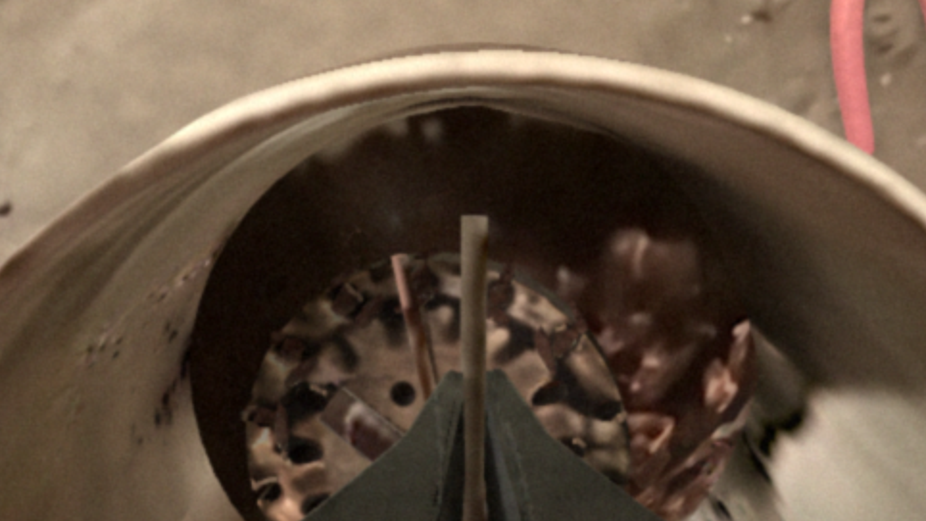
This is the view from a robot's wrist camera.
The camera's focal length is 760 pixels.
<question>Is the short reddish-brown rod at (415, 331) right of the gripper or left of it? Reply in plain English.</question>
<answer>For the short reddish-brown rod at (415, 331), it's left.</answer>
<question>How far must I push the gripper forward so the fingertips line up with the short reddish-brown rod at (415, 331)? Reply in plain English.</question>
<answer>The short reddish-brown rod at (415, 331) is 5.9 centimetres ahead.</answer>
